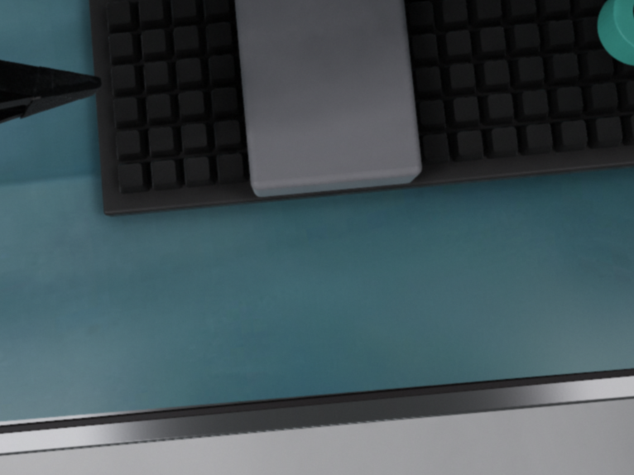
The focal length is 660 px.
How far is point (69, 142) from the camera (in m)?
0.395
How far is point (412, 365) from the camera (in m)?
0.377
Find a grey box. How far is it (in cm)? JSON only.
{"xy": [309, 9], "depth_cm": 34.1}
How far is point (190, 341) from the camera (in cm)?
38.3
